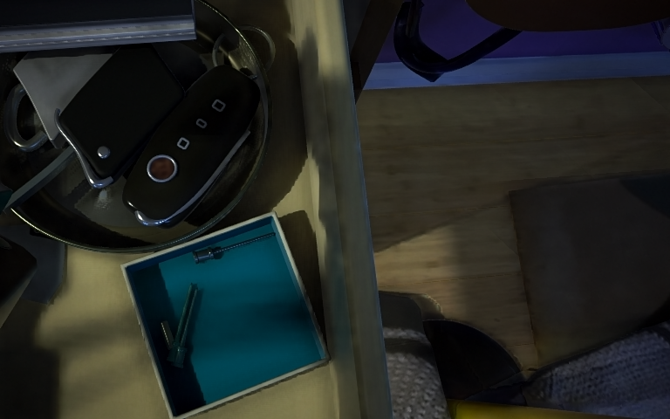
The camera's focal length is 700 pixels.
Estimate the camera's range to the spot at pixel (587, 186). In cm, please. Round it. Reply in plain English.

In this image, the depth of the spot at pixel (587, 186) is roughly 144 cm.

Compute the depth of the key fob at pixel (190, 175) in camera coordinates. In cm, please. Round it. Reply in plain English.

Looking through the camera, the key fob at pixel (190, 175) is about 31 cm away.

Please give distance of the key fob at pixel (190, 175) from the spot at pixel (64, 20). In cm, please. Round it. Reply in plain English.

The distance of the key fob at pixel (190, 175) from the spot at pixel (64, 20) is about 8 cm.

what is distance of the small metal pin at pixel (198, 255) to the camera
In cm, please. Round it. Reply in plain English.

The scene depth at the small metal pin at pixel (198, 255) is 32 cm.

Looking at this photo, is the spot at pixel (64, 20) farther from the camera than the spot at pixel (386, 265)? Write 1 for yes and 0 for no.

0

